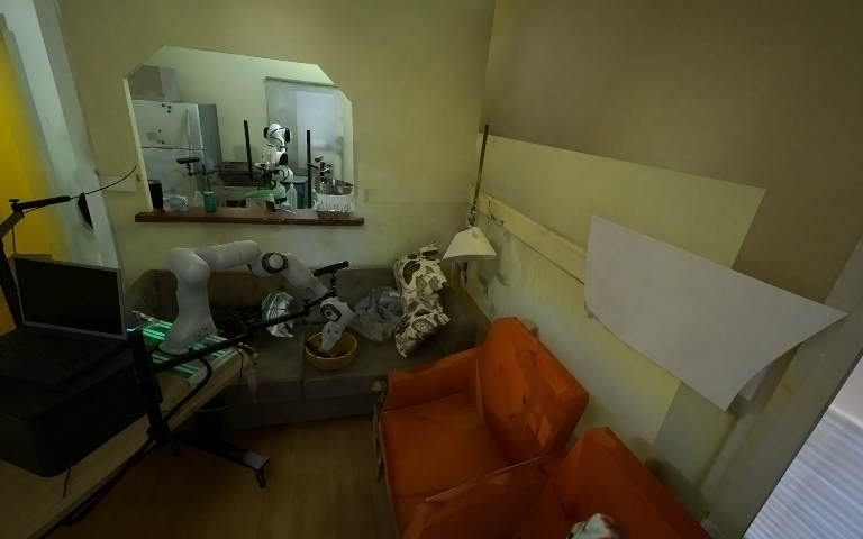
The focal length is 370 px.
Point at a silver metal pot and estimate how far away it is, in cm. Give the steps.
Location: (325, 185)
Edges: (314, 183), (351, 190)
Span in the image = √((351 − 314)² + (190 − 183)²) = 38 px
Physical span ≈ 23.3 cm
Depth = focal length × physical span ÷ span in the image = 370 × 23.3 ÷ 38 = 226.9 cm
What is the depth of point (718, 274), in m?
0.932
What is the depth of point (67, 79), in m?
1.850
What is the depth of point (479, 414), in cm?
173.4
